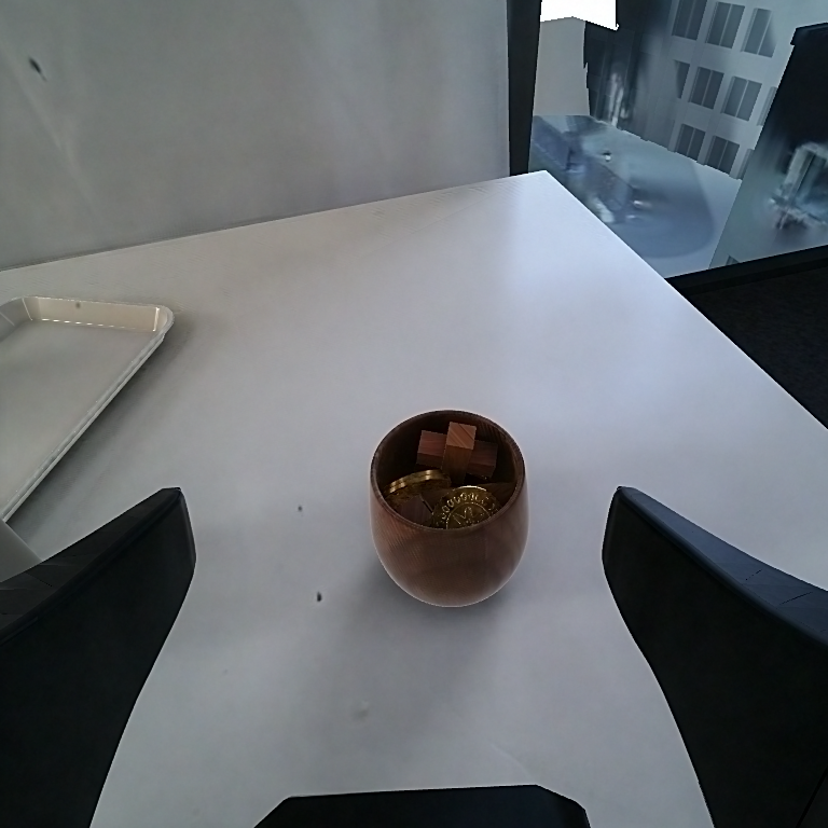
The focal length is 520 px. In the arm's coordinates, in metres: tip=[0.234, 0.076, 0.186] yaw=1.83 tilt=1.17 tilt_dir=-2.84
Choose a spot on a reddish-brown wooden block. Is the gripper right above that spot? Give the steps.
Reddish-brown wooden block: at (430, 443)
Where the gripper would land: (432, 693)
Error right in the picture: about 0.007 m
Error up in the picture: about 0.085 m
Picture right, in the arm's axes = (cos(yaw), sin(yaw)) = (cos(1.83), sin(1.83)) = (-0.256, 0.967)
Picture up, in the arm's axes = (-sin(yaw), cos(yaw)) = (-0.967, -0.256)
Move = error right * picture right + error up * picture up = 0.007 * (-0.256, 0.967) + 0.085 * (-0.967, -0.256) = (-0.084, -0.015) m
Goal = tip + move = (0.234, 0.076) + (-0.084, -0.015) = (0.150, 0.061) m
Distance to move = sqrt((-0.084)^2 + (-0.015)^2) = 0.085 m
Lined up (within 0.02 m)? 0.085 >= 0.02, so no
